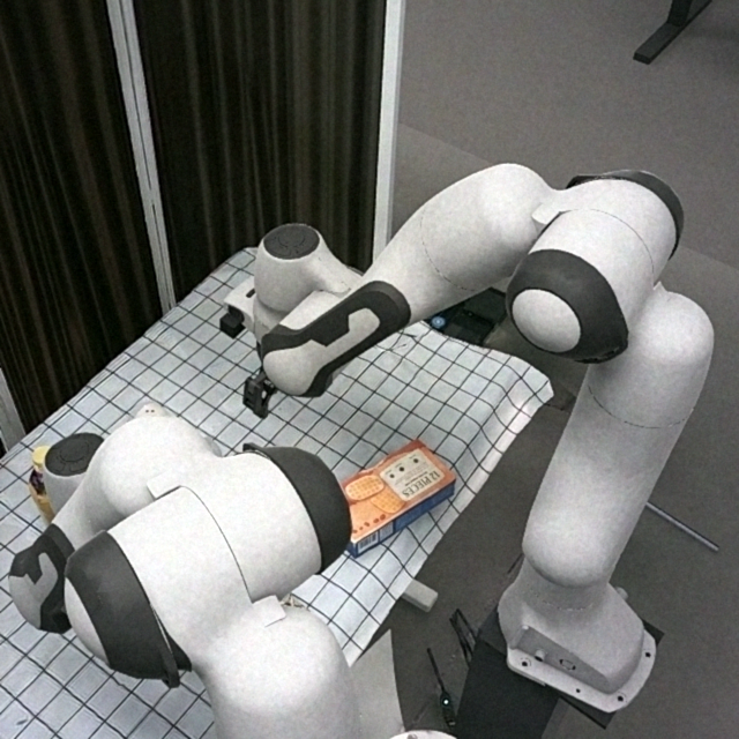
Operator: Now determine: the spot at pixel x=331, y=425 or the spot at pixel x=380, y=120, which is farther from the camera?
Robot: The spot at pixel x=380, y=120.
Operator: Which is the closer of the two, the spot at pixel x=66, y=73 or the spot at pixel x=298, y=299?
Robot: The spot at pixel x=298, y=299.
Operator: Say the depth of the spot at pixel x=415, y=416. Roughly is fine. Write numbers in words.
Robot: One hundred fifty-nine centimetres.
